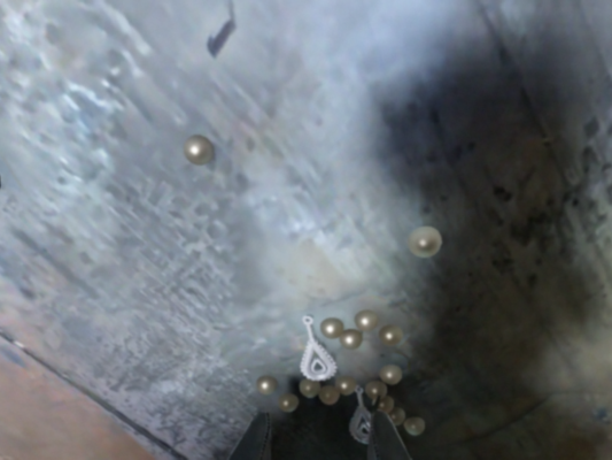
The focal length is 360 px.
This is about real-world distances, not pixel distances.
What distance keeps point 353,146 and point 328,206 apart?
0.050 ft

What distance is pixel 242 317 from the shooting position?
0.101 meters

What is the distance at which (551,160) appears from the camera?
0.078m

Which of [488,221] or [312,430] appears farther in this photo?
[312,430]

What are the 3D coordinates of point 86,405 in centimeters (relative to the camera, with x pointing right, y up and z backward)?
(-7.3, -5.9, -12.1)

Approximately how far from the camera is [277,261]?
3.64 inches

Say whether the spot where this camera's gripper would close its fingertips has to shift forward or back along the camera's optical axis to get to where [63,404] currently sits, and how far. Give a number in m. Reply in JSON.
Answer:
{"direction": "forward", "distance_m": 0.028}

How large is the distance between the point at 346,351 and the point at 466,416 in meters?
0.049

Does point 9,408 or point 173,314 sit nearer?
point 173,314

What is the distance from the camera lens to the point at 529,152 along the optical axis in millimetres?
77

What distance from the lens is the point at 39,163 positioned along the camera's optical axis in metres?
0.084

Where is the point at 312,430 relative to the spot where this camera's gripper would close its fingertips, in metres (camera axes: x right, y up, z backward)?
(-0.001, -0.017, -0.029)

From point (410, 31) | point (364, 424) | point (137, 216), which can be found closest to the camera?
point (410, 31)

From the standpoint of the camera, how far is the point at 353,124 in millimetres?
76

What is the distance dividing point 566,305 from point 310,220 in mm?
73

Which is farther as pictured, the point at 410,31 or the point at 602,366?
the point at 602,366

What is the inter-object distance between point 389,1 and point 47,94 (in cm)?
7.2

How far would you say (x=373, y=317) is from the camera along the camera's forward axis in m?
0.096

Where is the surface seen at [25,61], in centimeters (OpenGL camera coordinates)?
(-5.7, 3.4, -7.4)

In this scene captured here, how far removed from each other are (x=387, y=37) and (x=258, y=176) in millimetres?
39

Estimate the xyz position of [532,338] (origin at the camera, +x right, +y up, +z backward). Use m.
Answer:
(0.064, -0.031, -0.100)

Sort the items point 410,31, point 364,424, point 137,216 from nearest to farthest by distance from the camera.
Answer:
1. point 410,31
2. point 137,216
3. point 364,424

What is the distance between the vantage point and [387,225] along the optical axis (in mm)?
87

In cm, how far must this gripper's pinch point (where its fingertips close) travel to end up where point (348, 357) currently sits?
2.1

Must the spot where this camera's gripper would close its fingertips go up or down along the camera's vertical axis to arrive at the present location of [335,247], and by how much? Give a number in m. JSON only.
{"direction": "up", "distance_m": 0.047}

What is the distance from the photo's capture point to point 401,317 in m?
0.099
